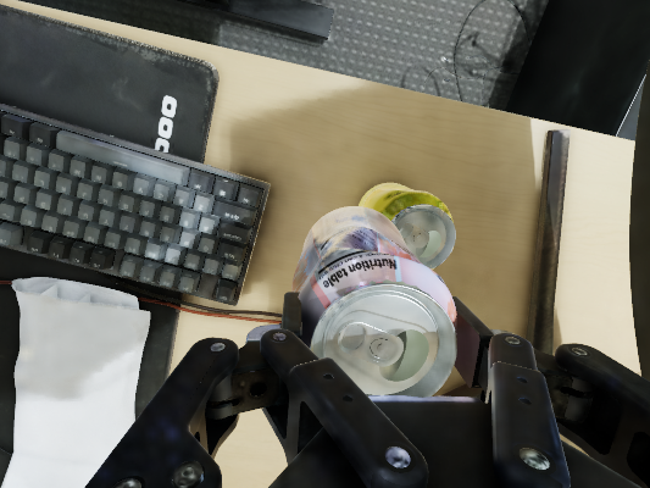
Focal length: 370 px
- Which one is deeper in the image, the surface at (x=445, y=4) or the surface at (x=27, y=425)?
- The surface at (x=445, y=4).
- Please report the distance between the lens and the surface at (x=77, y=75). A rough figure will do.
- 34 centimetres.
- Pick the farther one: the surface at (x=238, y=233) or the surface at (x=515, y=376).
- The surface at (x=238, y=233).
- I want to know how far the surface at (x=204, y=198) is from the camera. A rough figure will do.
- 35 centimetres.
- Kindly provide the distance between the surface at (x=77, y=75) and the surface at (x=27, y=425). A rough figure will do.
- 39 centimetres.
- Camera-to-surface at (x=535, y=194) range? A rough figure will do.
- 40 centimetres.
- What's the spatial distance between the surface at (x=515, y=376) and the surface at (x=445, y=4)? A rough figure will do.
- 120 centimetres.
